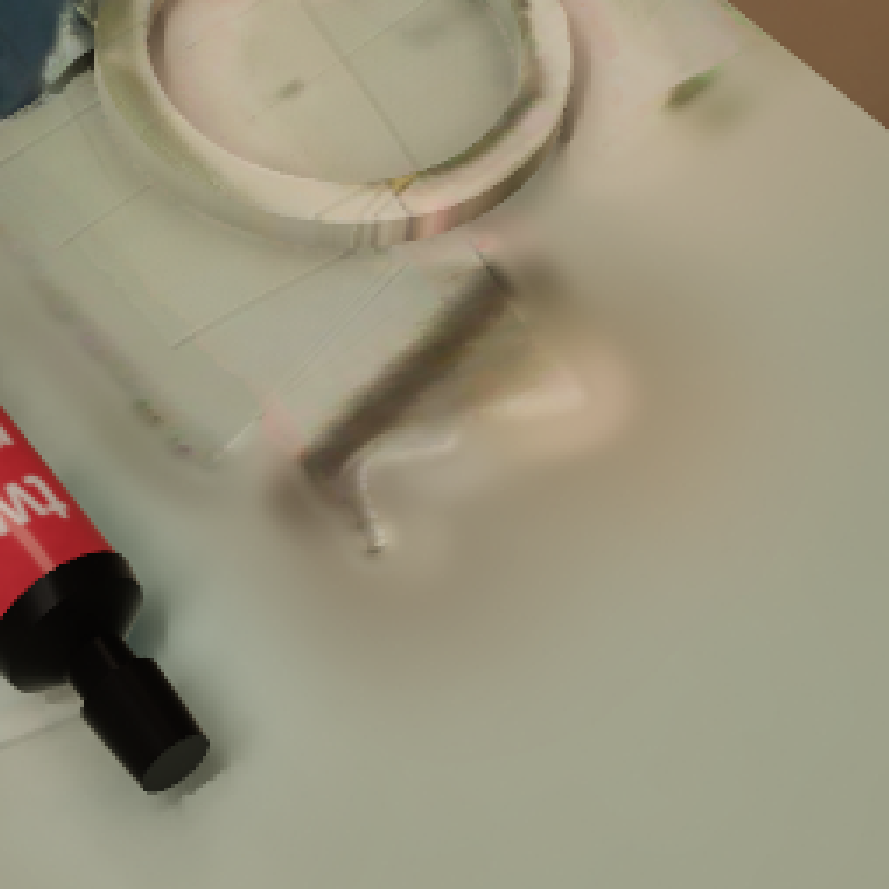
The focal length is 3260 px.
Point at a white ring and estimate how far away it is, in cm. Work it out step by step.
Position in the image: (323, 215)
Edges: (95, 59), (573, 59)
Apparent size = 573 - 95 = 478 px
Physical size ≈ 9.5 cm
Depth = focal length × physical size / apparent size = 3260 × 9.5 / 478 = 64.8 cm
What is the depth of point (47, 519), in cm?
55.5
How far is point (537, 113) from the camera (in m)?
0.637
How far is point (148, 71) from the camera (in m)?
0.638
